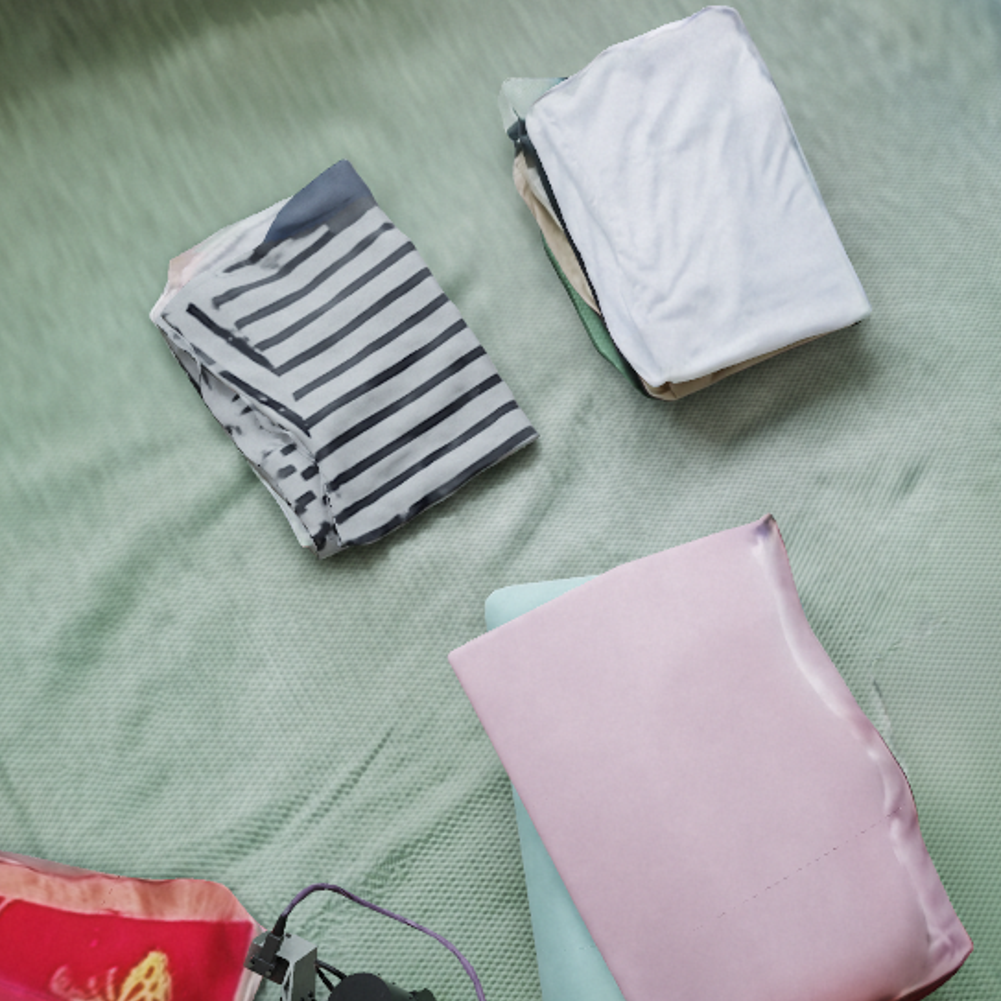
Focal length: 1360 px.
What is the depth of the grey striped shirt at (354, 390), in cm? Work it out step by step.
True size ≈ 32.8 cm
Edges: (256, 246), (433, 505)
Size in the image = √((433 - 256)² + (505 - 246)²) = 314 px
Distance = focal length · true size / size in the image = 1360 · 32.8 / 314 = 142.1 cm
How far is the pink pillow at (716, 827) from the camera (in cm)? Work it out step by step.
True size ≈ 30.0 cm
Edges: (573, 901), (884, 742)
Size in the image = √((884 - 573)² + (901 - 742)²) = 349 px
Distance = focal length · true size / size in the image = 1360 · 30.0 / 349 = 116.9 cm
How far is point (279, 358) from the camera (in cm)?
136.6
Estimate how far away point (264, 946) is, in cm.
112.6
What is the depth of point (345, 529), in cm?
132.6
